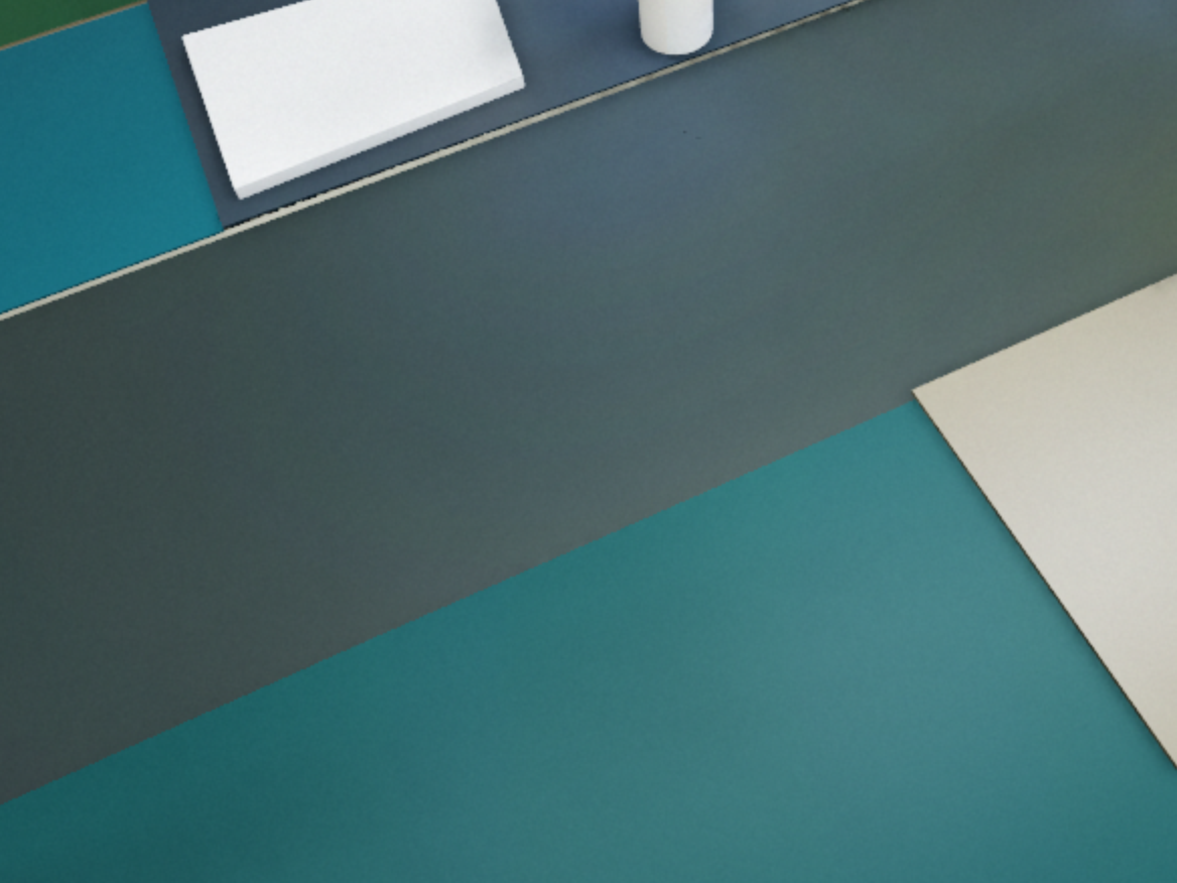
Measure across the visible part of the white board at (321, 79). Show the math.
Real size: about 24.4 cm
Endpoints: (209, 118), (501, 18)
Size in the image = sqrt((501 - 209)^2 + (118 - 18)^2) = 309 px
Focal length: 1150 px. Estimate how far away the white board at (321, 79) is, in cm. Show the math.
Distance from the camera = focal length * real size / size in the image = 1150 * 24.4 / 309 = 90.8 cm
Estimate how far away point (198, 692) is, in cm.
66.5
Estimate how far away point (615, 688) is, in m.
0.64
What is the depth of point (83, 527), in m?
0.73
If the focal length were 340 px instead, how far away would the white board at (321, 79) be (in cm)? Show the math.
Distance from the camera = focal length * real size / size in the image = 340 * 24.4 / 309 = 26.8 cm
